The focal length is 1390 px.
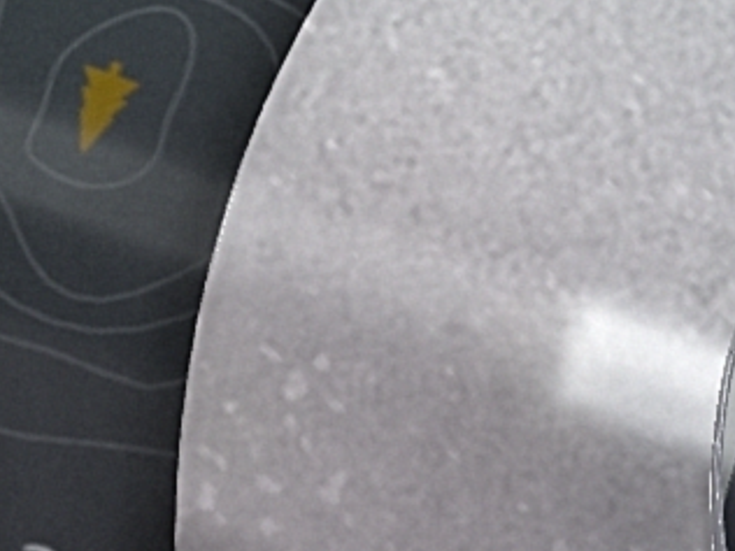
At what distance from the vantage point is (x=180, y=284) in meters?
0.146

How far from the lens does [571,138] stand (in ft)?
0.425

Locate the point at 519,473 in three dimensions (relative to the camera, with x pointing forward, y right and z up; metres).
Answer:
(0.127, 0.014, -0.018)

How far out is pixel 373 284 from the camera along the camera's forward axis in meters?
0.129

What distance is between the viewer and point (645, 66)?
13.0cm

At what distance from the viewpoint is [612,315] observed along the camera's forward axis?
0.421ft

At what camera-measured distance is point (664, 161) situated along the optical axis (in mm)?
129

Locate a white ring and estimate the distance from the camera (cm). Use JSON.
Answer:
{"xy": [610, 117], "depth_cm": 13.0}

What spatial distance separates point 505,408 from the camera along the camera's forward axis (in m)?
0.128

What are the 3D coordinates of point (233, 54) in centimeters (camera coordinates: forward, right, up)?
(14.8, -1.4, 2.4)

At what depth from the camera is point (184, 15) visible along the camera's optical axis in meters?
0.148
